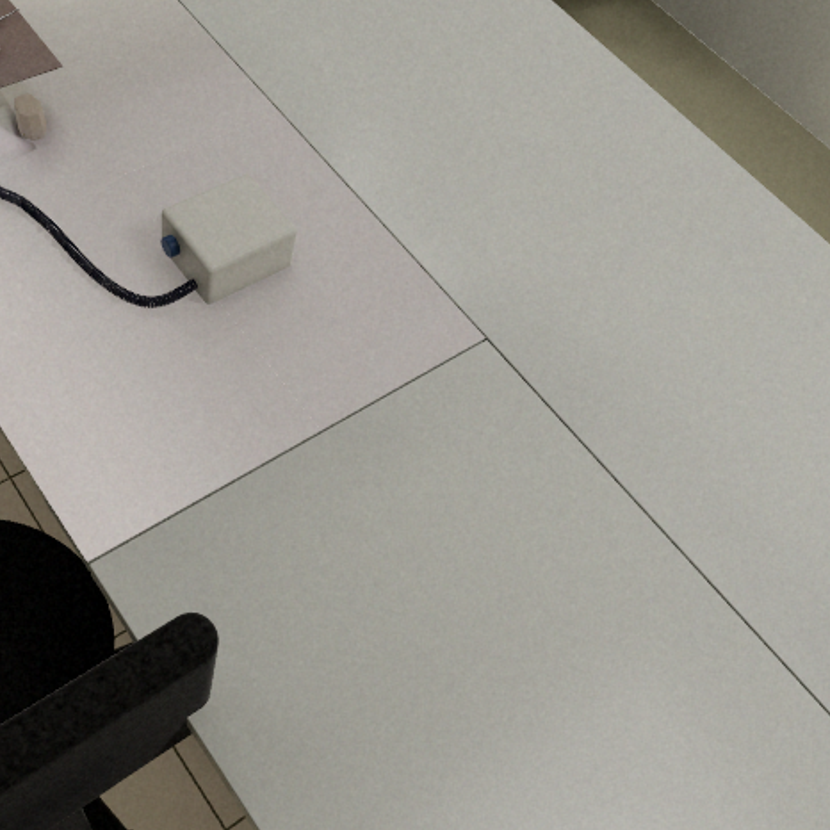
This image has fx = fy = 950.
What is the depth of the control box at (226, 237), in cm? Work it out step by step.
Actual size ≈ 15.6 cm
Opposite edges: (174, 262), (281, 212)
Apparent size = √((281 - 174)² + (262 - 212)²) = 118 px
Distance from the camera = focal length × actual size / apparent size = 950 × 15.6 / 118 = 125.6 cm
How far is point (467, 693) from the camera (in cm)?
103.8
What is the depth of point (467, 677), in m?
1.047
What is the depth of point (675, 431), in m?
1.249
